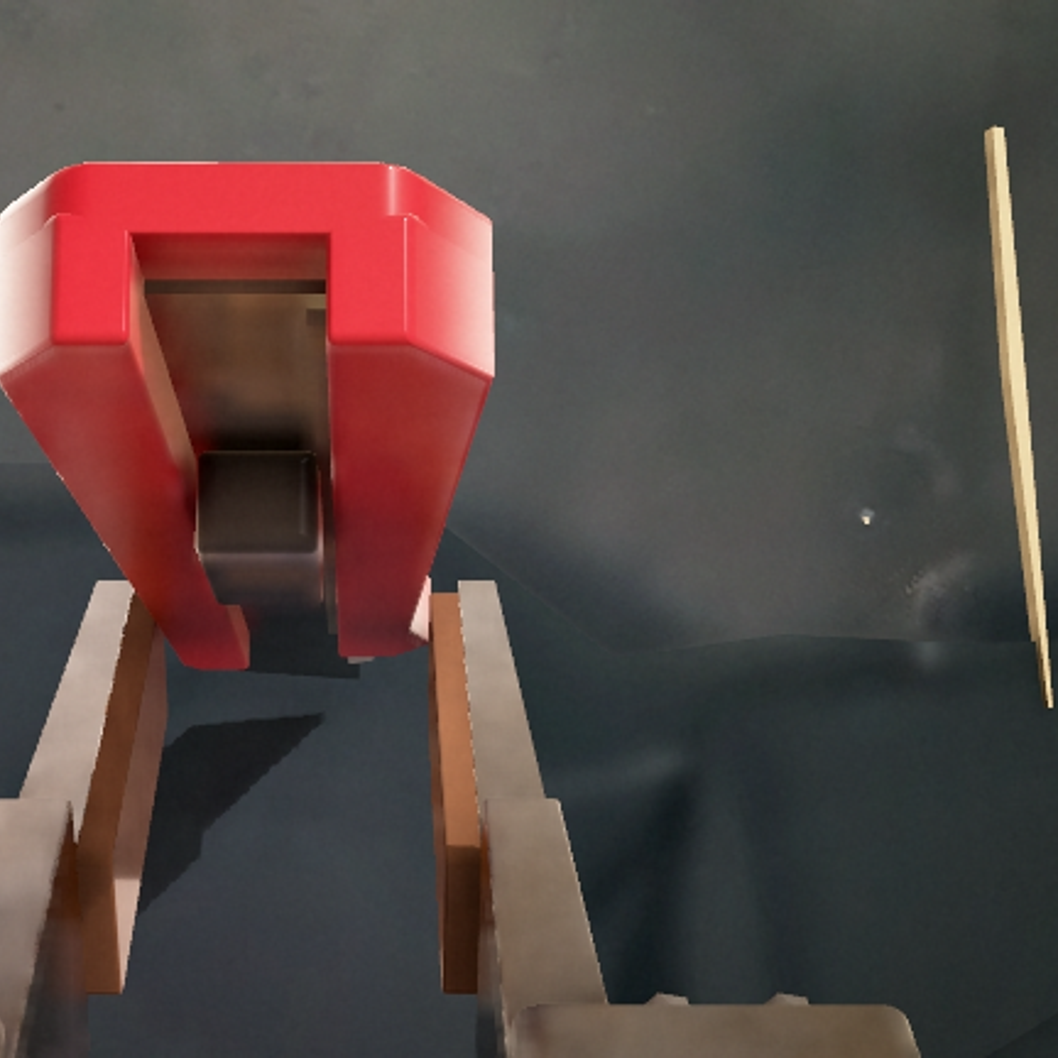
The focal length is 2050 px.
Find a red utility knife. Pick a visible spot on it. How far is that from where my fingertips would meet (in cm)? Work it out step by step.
Where the fingertips would meet: at (297, 653), depth ≈ 21.3 cm
Red utility knife: at (285, 429), depth ≈ 14.8 cm
Forward = object depth − fingertip depth = 14.8 − 21.3 = -6.5 cm
Right of the fingertips ≈ 0.1 cm
Down from the fingertips ≈ -2.0 cm
Straight-line distance = √(forward² + right² + down²) = √((-6.5)² + 0.1² + (-2.0)²) = 6.8 cm
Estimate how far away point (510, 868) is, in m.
0.158
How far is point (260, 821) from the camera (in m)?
0.280
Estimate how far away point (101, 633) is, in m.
0.201
